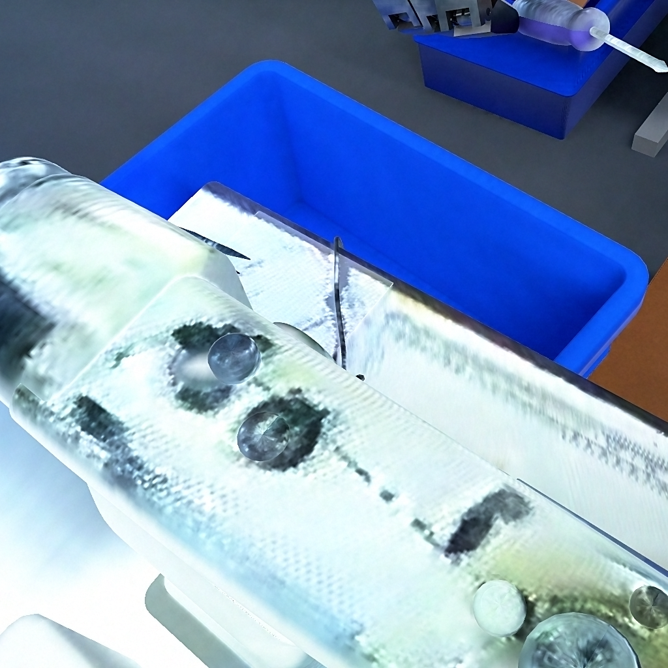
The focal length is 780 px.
Operator: I need the actual distance from the screwdriver near x=592, y=29 to the surface at x=572, y=24, not the on-screen one. Report lengths in inches.
Robot: 0.5 in
Operator: Between the surface at x=411, y=443 and the screwdriver near x=592, y=29, what's closest to the camera?
Robot: the surface at x=411, y=443
Operator: What is the depth value of the surface at x=572, y=24? Report lengths in inches.
Robot: 18.5 in
Operator: please estimate depth for the surface at x=321, y=254
Report lengths in inches.
Robot: 24.4 in
Operator: Give an estimate of the distance between the surface at x=524, y=618 and the surface at x=321, y=254. Report lengths in inches.
Robot: 16.2 in
Operator: Please give distance of the surface at x=468, y=650 from the surface at x=411, y=443. Report lengths in inches.
Robot: 2.8 in
